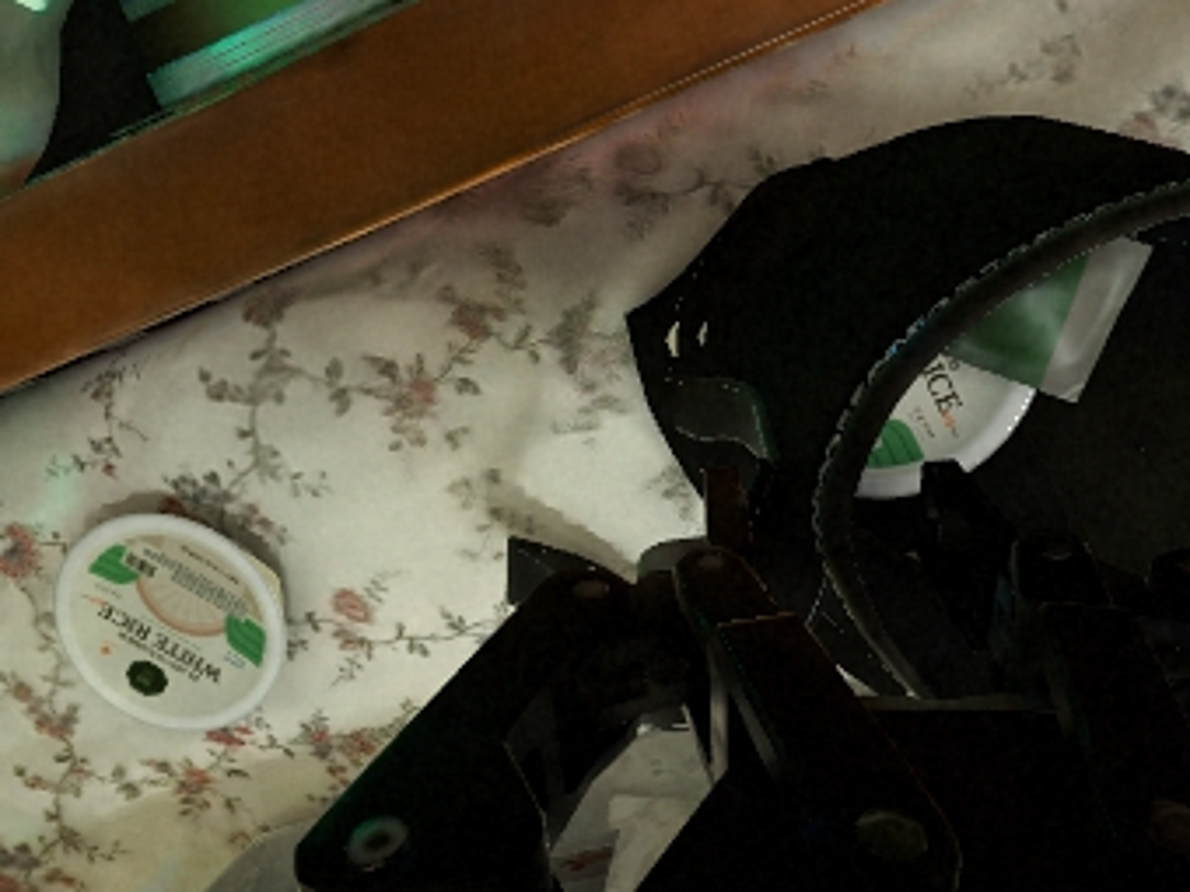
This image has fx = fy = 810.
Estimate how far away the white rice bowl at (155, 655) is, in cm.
48.0
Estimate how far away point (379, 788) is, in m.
0.084
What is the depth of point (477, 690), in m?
0.098
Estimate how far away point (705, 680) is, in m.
0.125
